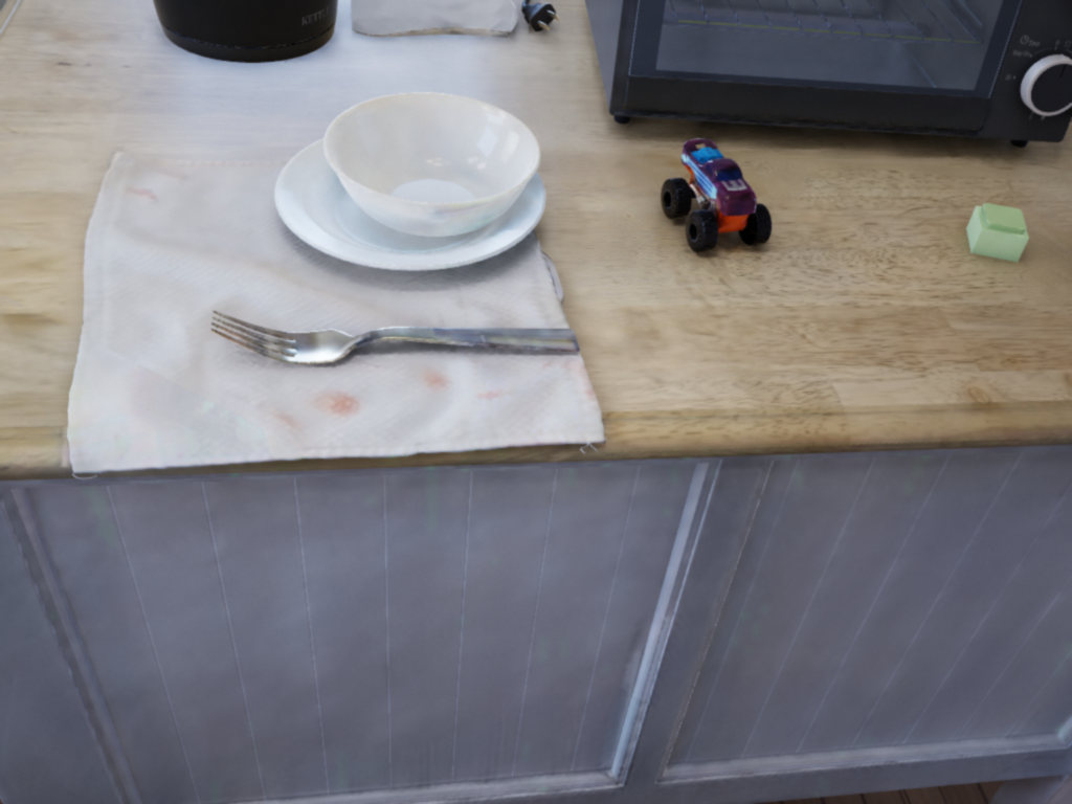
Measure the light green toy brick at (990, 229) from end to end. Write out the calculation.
Real size ≈ 4.4 cm
Endpoints: (967, 225), (1028, 237)
Size in the image = √((1028 - 967)² + (237 - 225)²) = 62 px
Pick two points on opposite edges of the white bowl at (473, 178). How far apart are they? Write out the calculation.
Real size ≈ 13.1 cm
Endpoints: (328, 164), (539, 164)
Size in the image = 539 - 328 = 211 px
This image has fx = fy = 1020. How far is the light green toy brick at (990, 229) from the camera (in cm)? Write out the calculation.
Distance = focal length · real size / size in the image = 1020 · 4.4 / 62 = 72.4 cm
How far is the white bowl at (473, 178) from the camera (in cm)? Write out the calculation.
Distance = focal length · real size / size in the image = 1020 · 13.1 / 211 = 63.3 cm
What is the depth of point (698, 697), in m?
0.82
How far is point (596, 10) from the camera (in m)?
0.85
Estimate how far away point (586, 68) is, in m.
0.87
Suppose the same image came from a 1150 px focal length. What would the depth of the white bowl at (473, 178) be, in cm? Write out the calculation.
Distance = focal length · real size / size in the image = 1150 · 13.1 / 211 = 71.4 cm
